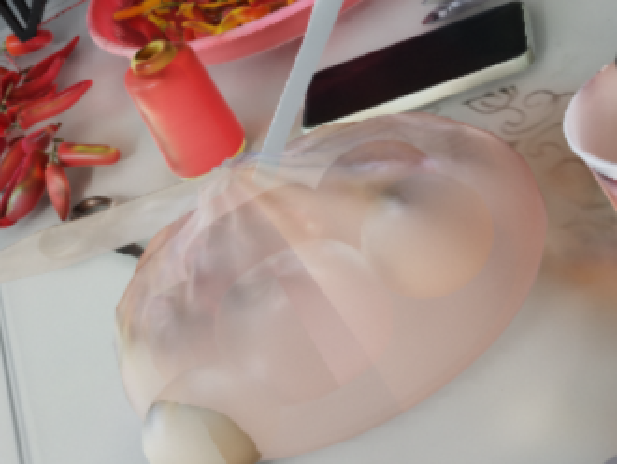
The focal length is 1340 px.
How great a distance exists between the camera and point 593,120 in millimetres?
751

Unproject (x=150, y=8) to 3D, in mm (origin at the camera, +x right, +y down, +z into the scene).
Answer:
(-144, -204, 1208)

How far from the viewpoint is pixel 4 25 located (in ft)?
5.975

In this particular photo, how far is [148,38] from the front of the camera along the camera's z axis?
1197mm

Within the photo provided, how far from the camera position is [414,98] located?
941 mm

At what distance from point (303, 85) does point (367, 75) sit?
0.810 ft

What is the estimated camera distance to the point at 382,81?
3.194 feet

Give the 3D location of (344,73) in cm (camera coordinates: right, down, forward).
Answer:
(2.7, -11.8, 100.6)

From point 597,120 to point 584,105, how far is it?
0.044 feet

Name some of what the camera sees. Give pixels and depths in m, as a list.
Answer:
- red thread spool (182, 122): 0.967 m
- black phone (404, 88): 0.952 m

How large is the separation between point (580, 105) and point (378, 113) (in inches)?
9.03

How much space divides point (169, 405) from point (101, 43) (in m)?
0.521

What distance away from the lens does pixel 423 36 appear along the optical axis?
998 millimetres

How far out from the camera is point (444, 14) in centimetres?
100.4

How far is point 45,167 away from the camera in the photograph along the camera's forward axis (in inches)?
42.51
